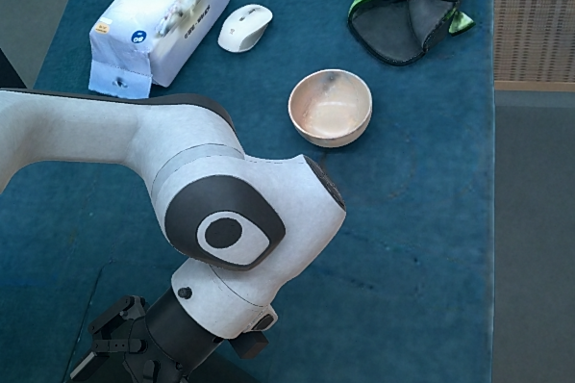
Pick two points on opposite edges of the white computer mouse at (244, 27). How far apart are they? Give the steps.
Real size ≈ 5.9 cm
Opposite edges: (227, 18), (260, 36)
Size in the image = √((260 − 227)² + (36 − 18)²) = 38 px
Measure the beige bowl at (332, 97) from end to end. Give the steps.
Real size ≈ 11.9 cm
Opposite edges: (288, 108), (372, 108)
Size in the image = 372 − 288 = 84 px
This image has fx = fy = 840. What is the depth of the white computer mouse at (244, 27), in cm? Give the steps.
Depth = focal length × real size ÷ size in the image = 840 × 5.9 ÷ 38 = 130.4 cm
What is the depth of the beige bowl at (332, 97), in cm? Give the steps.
Depth = focal length × real size ÷ size in the image = 840 × 11.9 ÷ 84 = 119.0 cm
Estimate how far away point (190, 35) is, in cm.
127.7
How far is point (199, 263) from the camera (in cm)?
79.0
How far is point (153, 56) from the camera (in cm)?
120.8
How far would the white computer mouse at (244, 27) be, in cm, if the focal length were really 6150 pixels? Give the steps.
Depth = focal length × real size ÷ size in the image = 6150 × 5.9 ÷ 38 = 954.9 cm
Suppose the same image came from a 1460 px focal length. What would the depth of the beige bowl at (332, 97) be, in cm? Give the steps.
Depth = focal length × real size ÷ size in the image = 1460 × 11.9 ÷ 84 = 206.8 cm
